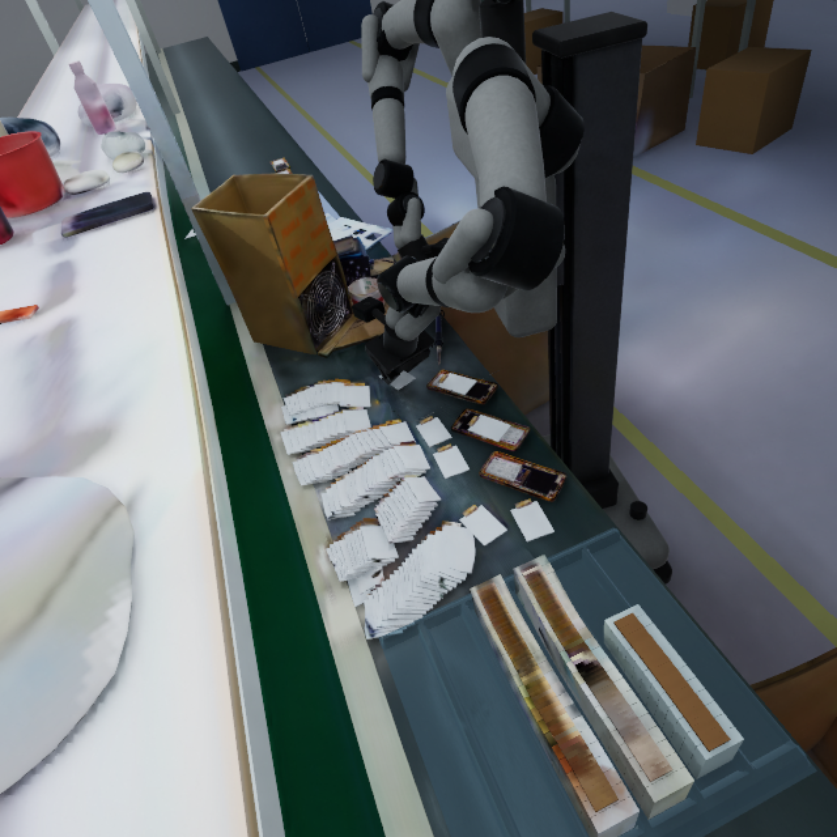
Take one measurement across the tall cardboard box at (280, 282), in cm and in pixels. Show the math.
Actual size ≈ 35.9 cm
Edges: (246, 174), (302, 351)
Size in the image = √((302 − 246)² + (351 − 174)²) = 186 px
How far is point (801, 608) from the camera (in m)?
1.411
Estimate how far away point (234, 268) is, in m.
1.133
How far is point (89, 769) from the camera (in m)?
0.306
